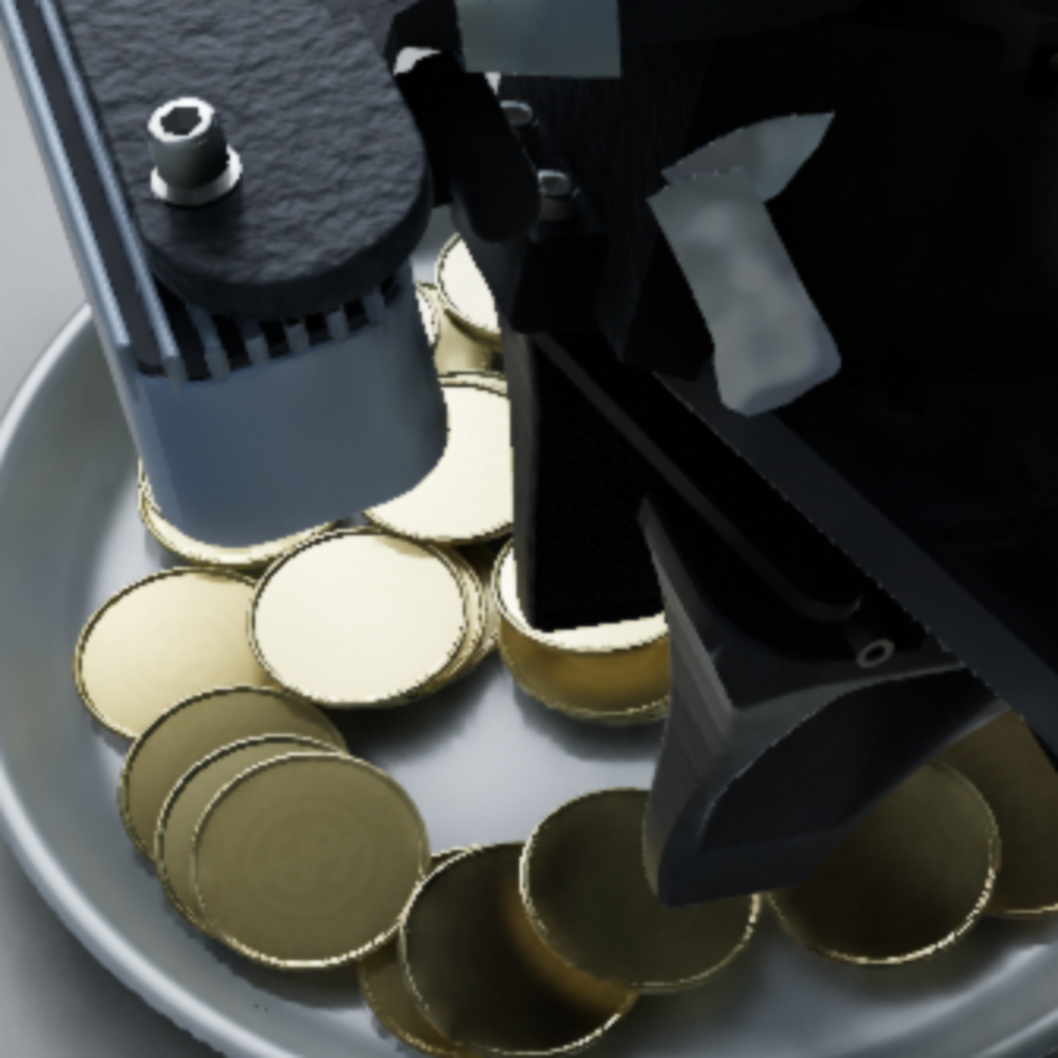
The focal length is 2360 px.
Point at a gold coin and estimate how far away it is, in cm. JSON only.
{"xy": [338, 842], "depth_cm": 33.0}
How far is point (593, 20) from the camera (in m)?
0.187
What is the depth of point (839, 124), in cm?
20.3
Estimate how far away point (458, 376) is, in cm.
38.7
